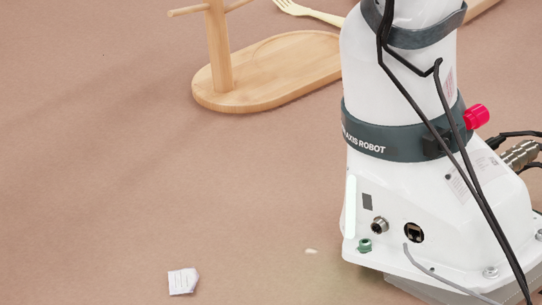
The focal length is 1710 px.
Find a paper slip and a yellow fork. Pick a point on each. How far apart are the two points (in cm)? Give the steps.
Paper slip: at (182, 282), depth ≈ 171.6 cm
Yellow fork: at (293, 7), depth ≈ 224.0 cm
Difference across the image ≈ 35.1 cm
Depth difference = 224.0 - 171.6 = 52.4 cm
Total distance = √(difference across the image² + depth difference²) = √(35.1² + 52.4²) = 63.1 cm
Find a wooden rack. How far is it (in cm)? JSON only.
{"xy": [310, 51], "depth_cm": 211.2}
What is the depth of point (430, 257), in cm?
164.9
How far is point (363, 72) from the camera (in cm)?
160.3
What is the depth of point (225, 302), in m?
1.689
